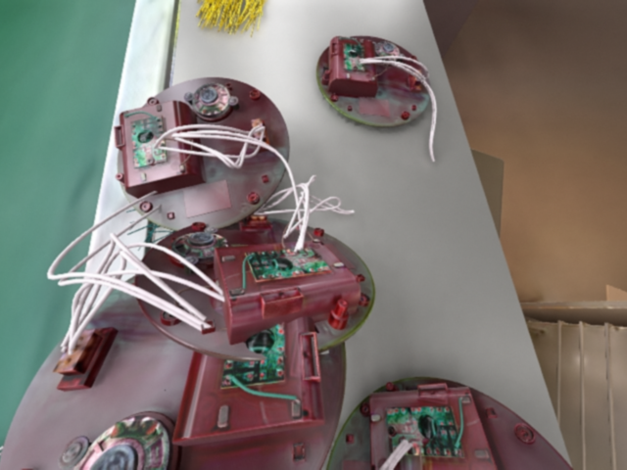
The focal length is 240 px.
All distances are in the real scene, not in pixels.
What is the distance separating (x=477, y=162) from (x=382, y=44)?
46.8cm

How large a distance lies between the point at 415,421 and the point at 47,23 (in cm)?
45.7

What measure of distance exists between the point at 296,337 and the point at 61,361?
8.8cm

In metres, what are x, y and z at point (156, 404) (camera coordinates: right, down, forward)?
(-0.058, 0.064, 0.090)

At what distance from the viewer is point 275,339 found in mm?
89

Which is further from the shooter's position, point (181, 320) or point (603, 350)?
point (603, 350)

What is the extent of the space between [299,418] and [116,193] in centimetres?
21.3

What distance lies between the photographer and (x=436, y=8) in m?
1.046

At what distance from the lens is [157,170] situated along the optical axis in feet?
0.506

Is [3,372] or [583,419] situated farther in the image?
[583,419]

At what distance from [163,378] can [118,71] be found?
0.282m

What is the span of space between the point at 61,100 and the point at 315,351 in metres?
0.305

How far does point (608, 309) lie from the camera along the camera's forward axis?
62.4 cm

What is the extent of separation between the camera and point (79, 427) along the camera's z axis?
0.280ft

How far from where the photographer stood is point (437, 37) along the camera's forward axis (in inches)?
45.76

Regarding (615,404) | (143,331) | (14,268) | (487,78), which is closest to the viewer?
(143,331)

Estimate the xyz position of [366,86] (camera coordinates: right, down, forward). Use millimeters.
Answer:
(53, -146, 231)

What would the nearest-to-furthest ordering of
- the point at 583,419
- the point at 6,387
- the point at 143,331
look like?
the point at 143,331 < the point at 6,387 < the point at 583,419

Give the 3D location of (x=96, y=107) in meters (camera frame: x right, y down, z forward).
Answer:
(-0.194, -0.115, 0.216)

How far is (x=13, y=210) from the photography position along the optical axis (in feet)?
0.603

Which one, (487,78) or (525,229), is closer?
(525,229)

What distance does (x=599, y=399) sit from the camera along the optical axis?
57.3 cm

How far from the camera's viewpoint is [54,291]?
0.170 meters
